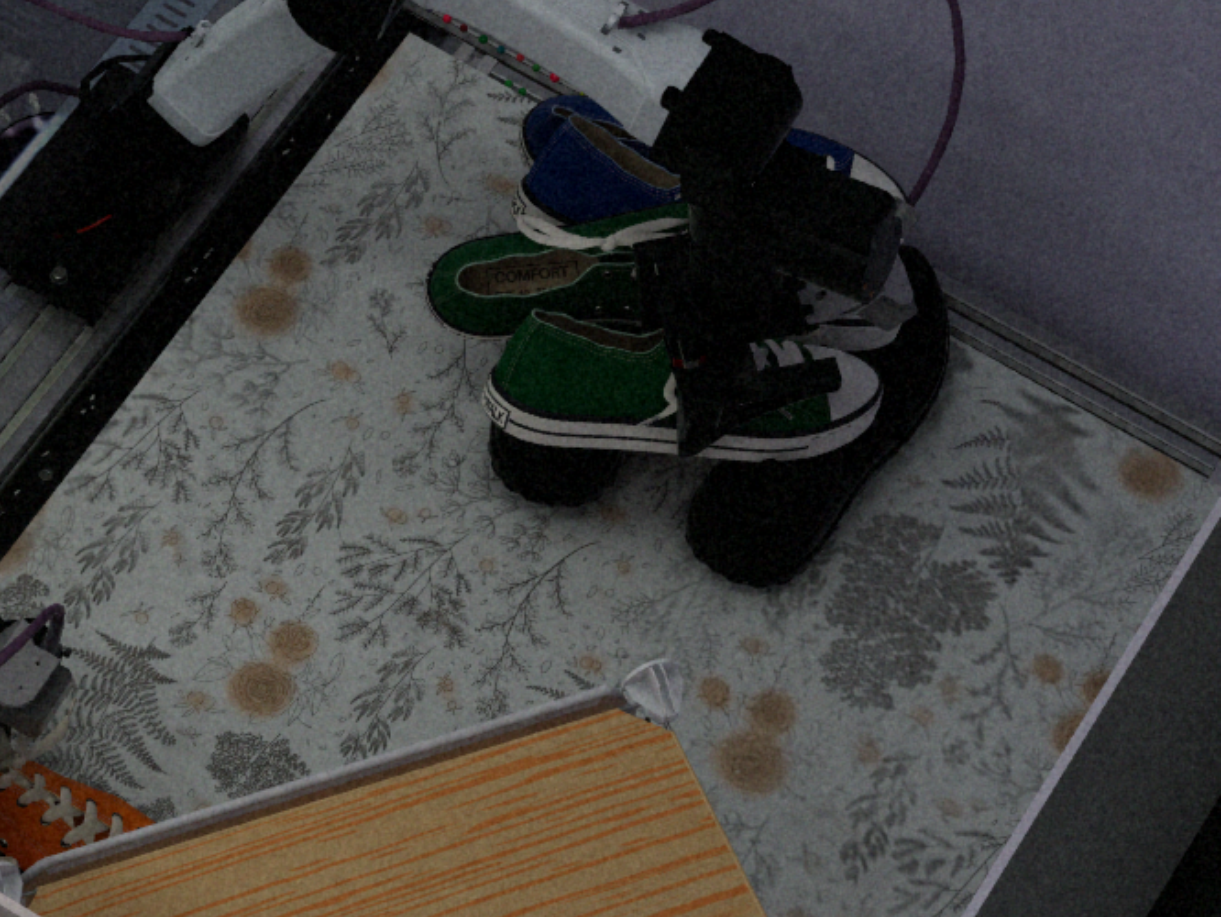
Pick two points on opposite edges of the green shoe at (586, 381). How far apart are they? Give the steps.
Actual size ≈ 7.8 cm
Endpoints: (576, 447), (596, 324)
Apparent size = √((596 - 576)² + (447 - 324)²) = 125 px
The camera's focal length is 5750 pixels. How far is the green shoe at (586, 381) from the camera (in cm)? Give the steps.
Depth = focal length · actual size / apparent size = 5750 · 7.8 / 125 = 358.8 cm
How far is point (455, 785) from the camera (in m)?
3.25
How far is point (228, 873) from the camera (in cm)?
320.0
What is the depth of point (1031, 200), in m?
3.83
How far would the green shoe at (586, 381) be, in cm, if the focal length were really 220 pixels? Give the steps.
Depth = focal length · actual size / apparent size = 220 · 7.8 / 125 = 13.7 cm
